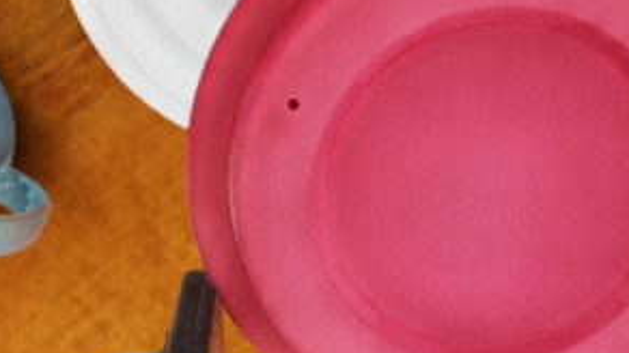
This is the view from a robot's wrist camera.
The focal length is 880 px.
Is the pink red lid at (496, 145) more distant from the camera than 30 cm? Nope.
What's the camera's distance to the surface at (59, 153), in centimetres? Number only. 33.6
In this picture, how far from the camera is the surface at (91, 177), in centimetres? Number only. 33.8
